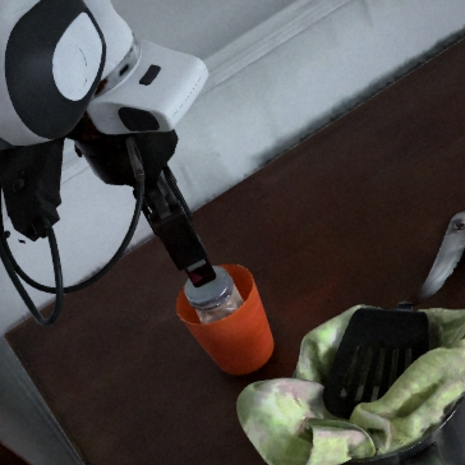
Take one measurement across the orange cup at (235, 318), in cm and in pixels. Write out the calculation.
True size ≈ 6.7 cm
Opposite edges: (197, 340), (261, 304)
Size in pixels = √((261 - 197)² + (340 - 304)²) = 73 px
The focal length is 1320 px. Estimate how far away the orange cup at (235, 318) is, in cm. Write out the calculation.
Depth = focal length × true size / size in pixels = 1320 × 6.7 / 73 = 121.2 cm
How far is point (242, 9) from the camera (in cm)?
136.8
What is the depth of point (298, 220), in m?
1.367
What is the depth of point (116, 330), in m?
1.346
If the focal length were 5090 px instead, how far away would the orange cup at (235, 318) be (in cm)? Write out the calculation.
Depth = focal length × true size / size in pixels = 5090 × 6.7 / 73 = 467.2 cm
